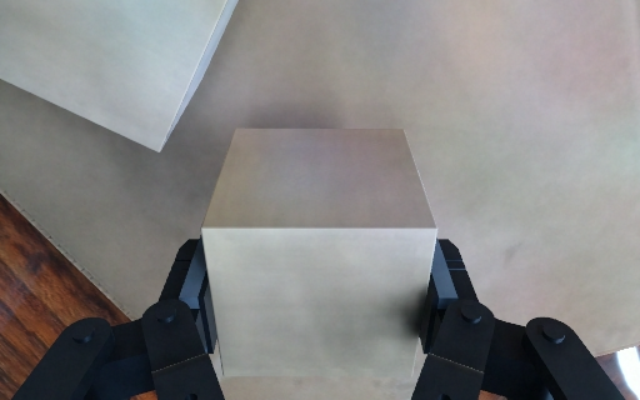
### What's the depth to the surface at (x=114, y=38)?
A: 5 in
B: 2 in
A

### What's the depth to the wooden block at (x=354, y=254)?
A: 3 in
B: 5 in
B

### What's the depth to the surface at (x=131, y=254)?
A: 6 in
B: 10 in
B

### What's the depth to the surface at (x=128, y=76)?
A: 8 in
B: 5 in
B

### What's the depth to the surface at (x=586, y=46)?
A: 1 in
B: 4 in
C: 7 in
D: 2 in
C

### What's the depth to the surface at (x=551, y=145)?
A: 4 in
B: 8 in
B

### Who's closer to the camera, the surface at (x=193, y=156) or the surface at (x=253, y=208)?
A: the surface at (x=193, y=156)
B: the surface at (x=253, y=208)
B

